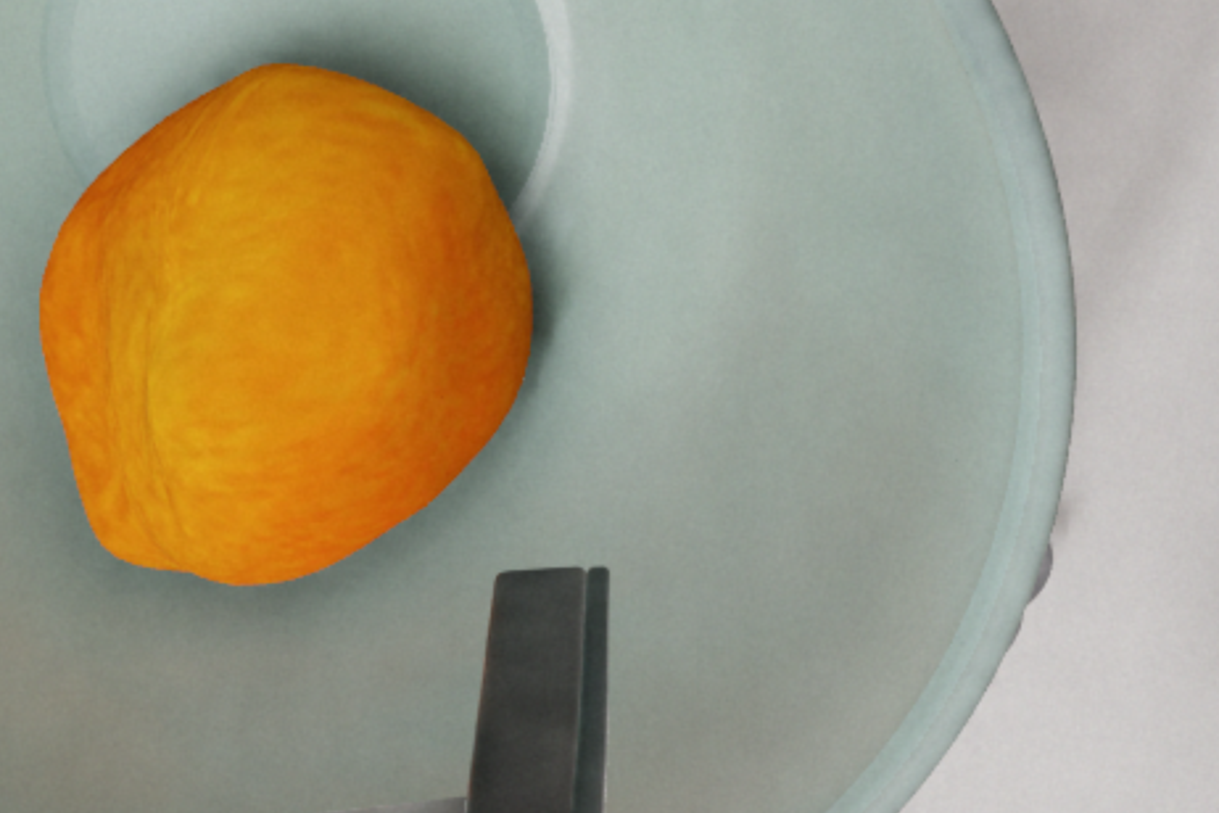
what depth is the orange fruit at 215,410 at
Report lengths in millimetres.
Somewhere near 272 millimetres.
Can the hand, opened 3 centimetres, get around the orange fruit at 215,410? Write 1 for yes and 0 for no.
0
